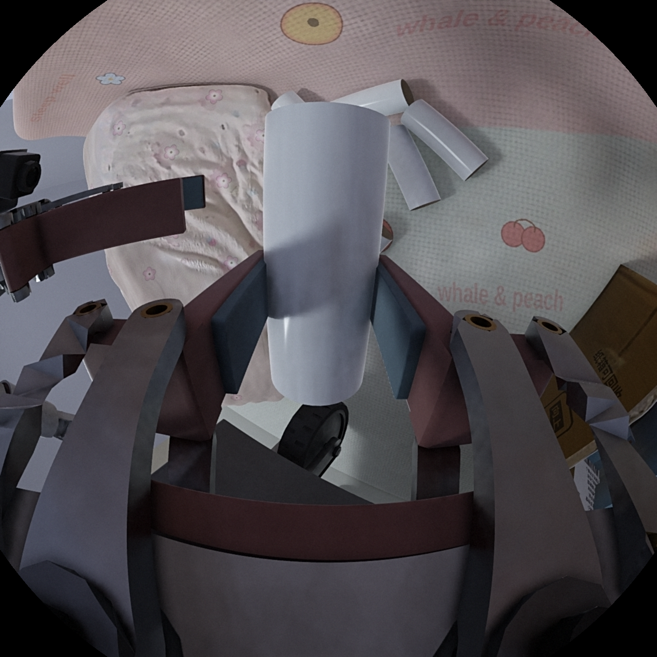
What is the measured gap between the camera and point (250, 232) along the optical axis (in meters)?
0.401

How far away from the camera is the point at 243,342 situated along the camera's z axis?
0.064 meters

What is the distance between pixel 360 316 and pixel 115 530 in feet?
0.279

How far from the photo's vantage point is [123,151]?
0.270m

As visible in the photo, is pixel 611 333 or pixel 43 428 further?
pixel 43 428

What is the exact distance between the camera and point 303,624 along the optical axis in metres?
0.010

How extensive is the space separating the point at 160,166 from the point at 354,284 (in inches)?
16.36

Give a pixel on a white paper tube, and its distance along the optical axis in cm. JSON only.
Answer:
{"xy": [325, 140], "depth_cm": 5.9}

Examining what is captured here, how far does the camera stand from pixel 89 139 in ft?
0.809

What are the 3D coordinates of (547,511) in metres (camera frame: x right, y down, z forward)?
(0.017, 0.014, 0.013)

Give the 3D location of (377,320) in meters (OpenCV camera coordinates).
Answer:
(0.015, -0.003, 0.085)

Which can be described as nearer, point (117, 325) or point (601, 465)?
point (117, 325)

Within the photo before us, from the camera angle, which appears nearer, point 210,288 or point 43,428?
point 210,288

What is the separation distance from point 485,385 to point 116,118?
502mm

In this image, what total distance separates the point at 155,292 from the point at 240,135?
0.296m

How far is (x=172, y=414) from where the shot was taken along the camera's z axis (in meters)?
0.044

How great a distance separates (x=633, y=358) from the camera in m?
0.119

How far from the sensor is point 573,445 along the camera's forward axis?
0.466 ft
